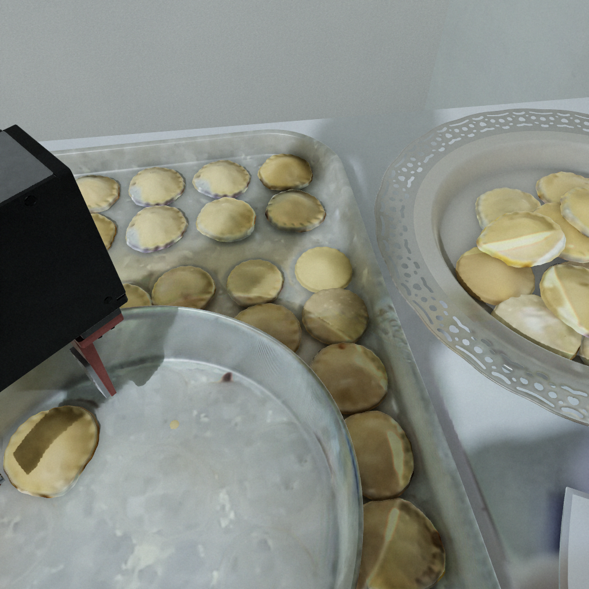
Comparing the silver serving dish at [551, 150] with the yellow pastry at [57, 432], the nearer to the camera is the yellow pastry.
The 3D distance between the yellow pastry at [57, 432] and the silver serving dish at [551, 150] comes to 41.8 centimeters.
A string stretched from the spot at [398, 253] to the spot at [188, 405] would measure 17.2 centimeters.
